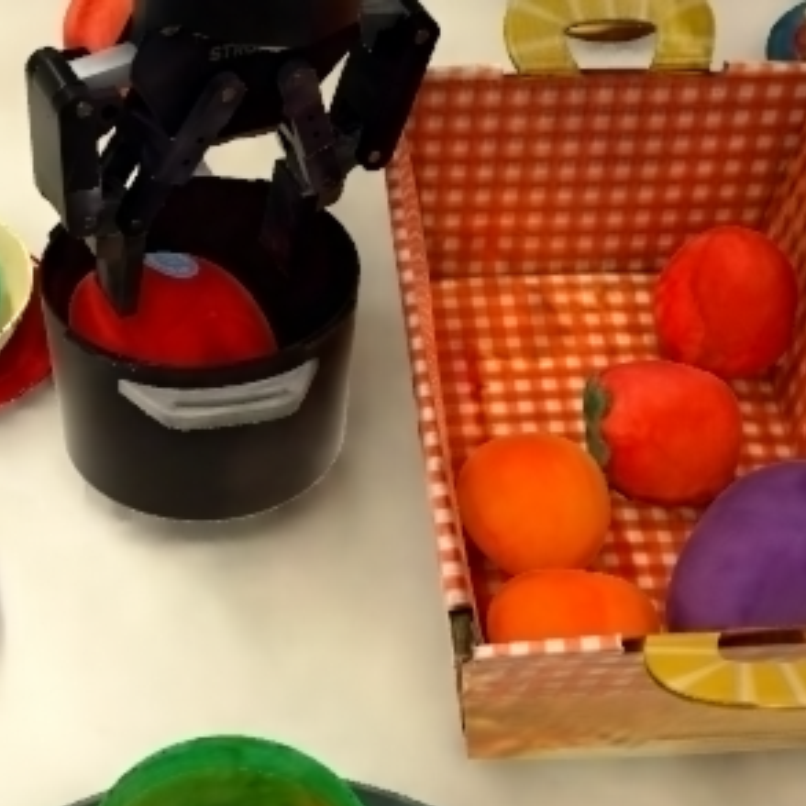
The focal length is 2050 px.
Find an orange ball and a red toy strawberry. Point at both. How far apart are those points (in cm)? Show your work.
Orange ball: pixel (518, 529), depth ≈ 70.1 cm
Red toy strawberry: pixel (634, 438), depth ≈ 72.5 cm
Gap in the image plane ≈ 5.6 cm
Depth gap = 72.5 - 70.1 = 2.4 cm
Total distance = sqrt(gap in the image plane^2 + depth gap^2) = sqrt(5.6^2 + 2.4^2) = 6.1 cm
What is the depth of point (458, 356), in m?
0.80
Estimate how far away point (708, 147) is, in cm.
78.6
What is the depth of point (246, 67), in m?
0.66
